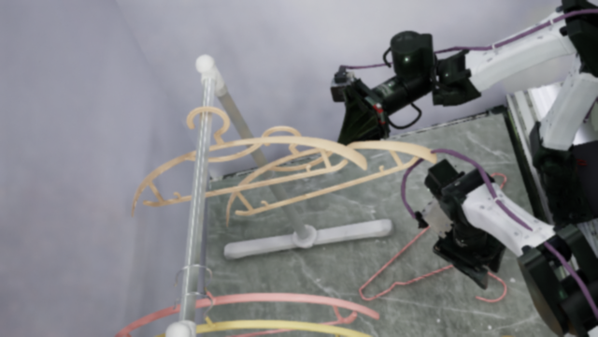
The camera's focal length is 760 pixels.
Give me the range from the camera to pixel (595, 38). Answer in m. ~1.19m.
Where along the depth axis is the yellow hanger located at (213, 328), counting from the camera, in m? ~1.01m.
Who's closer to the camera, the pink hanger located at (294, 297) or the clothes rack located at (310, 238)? The pink hanger.
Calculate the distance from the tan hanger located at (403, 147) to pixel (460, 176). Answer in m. ~0.11m.
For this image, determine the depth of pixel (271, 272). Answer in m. ~1.62m.
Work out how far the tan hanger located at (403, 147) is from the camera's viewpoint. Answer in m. ~1.29m.
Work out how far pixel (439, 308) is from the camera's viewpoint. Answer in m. ~1.45m.
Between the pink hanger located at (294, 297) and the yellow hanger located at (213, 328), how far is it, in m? ~0.12m.
